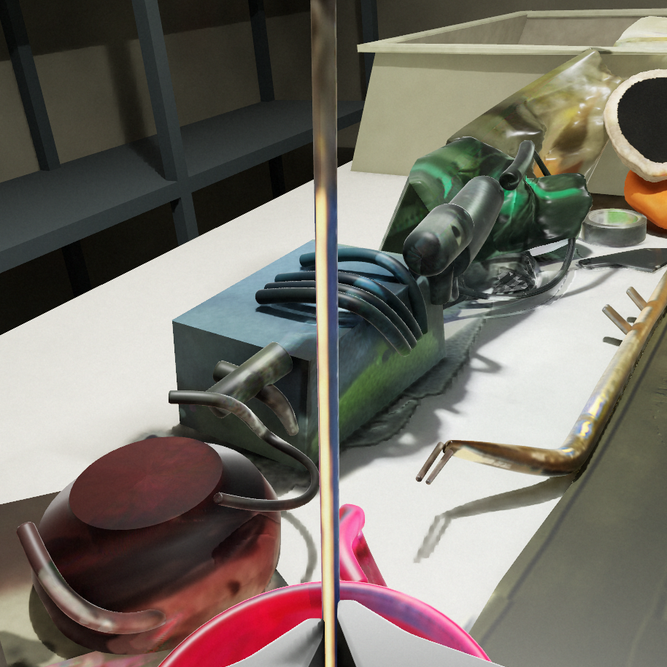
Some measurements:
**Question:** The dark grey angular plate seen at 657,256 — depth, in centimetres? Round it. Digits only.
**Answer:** 65

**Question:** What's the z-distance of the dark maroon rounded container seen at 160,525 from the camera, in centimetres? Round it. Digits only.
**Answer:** 28

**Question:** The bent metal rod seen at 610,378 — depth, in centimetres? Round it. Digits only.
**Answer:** 45

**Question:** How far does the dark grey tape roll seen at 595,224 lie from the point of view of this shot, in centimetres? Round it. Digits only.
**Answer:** 69

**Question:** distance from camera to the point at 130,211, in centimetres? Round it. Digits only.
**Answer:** 126

